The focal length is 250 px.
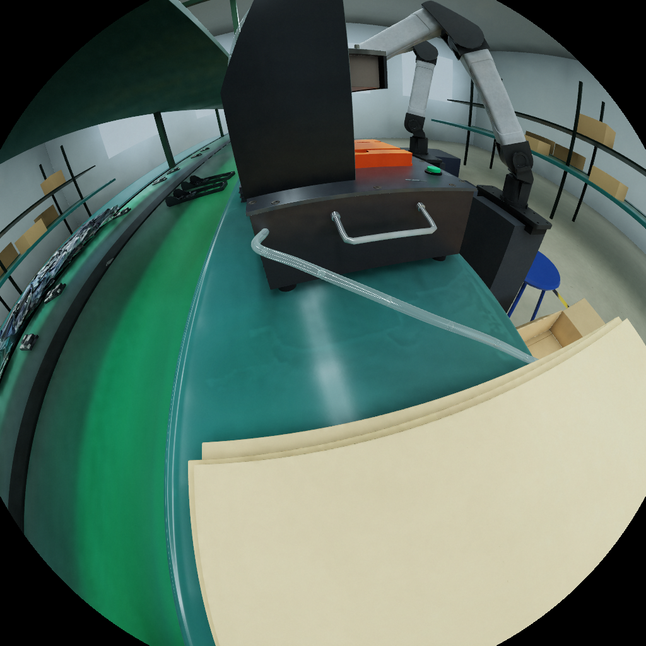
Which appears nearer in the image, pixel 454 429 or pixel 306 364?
pixel 454 429

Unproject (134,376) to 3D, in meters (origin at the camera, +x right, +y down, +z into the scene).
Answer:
(-0.215, 0.061, 0.227)

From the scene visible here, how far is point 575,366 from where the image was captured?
135 millimetres

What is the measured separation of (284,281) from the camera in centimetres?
25.3

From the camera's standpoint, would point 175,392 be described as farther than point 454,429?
Yes

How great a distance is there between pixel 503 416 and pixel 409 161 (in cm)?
28.7

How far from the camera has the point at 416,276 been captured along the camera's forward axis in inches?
10.83

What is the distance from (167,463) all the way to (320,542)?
136mm

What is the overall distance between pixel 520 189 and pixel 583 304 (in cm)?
41.2

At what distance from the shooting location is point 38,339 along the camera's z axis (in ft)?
0.962

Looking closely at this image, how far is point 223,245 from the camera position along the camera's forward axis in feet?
1.189

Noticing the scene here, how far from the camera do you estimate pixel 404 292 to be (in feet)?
0.849

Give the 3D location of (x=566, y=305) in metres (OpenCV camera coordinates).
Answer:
(1.642, -0.117, 1.139)

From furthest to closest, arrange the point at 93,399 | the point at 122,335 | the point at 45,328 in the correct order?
the point at 45,328 > the point at 122,335 > the point at 93,399

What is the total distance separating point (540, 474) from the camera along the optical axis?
0.308 feet

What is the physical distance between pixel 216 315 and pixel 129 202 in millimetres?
1156

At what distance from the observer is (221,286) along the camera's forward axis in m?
0.293
